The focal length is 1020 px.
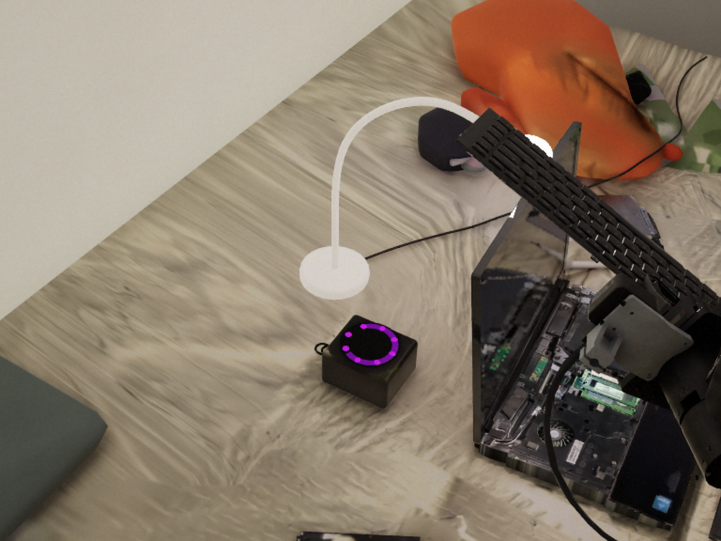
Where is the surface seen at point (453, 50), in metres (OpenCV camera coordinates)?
(0.178, -0.419, 1.939)

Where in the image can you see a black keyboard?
(566, 207)

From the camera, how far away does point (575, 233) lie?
0.889m

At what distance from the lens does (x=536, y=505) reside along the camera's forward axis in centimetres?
118.0

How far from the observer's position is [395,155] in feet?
5.518

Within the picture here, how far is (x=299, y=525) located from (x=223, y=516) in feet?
0.288

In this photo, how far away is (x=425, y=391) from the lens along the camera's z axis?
130.5 centimetres

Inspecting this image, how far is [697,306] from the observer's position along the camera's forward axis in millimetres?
808

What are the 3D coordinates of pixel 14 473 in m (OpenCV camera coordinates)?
(-0.387, 0.228, 1.130)

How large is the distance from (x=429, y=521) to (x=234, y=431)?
264 mm

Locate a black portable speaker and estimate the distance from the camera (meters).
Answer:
(375, 371), 1.251 meters

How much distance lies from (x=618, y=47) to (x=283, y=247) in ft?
2.812

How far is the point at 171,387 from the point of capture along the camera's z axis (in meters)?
1.294

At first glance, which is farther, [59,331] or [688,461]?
[59,331]

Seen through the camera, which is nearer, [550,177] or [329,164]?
[550,177]

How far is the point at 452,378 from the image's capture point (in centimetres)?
132.6

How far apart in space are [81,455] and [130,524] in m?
0.103

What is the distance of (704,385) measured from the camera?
30.85 inches

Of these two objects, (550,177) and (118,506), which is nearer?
(550,177)
